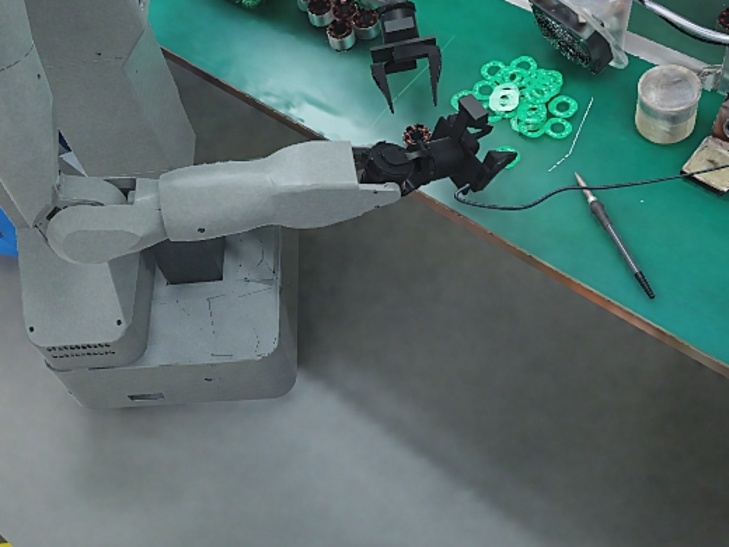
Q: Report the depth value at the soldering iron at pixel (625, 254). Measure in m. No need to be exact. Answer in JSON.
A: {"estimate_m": 1.5}
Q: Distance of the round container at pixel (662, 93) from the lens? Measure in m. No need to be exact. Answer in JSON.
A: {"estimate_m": 1.6}
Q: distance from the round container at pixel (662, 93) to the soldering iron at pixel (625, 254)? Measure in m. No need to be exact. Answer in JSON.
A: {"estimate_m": 0.3}
